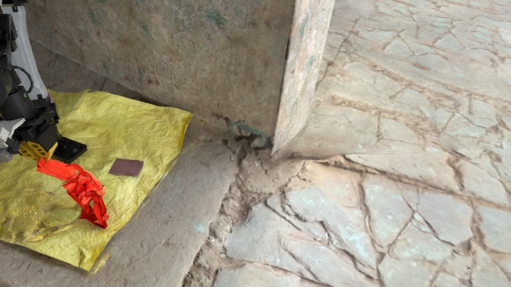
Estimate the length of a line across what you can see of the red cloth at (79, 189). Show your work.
Physical size ≈ 16.2 cm
Opposite edges: (53, 160), (107, 220)
Size in the image = √((107 − 53)² + (220 − 160)²) = 81 px
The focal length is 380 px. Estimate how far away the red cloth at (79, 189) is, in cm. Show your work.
Distance = focal length × physical size ÷ size in the image = 380 × 16.2 ÷ 81 = 76.0 cm
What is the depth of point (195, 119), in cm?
108.4
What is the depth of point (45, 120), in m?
0.677
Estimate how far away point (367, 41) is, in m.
1.700
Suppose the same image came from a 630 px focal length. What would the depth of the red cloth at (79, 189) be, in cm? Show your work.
Distance = focal length × physical size ÷ size in the image = 630 × 16.2 ÷ 81 = 126.0 cm
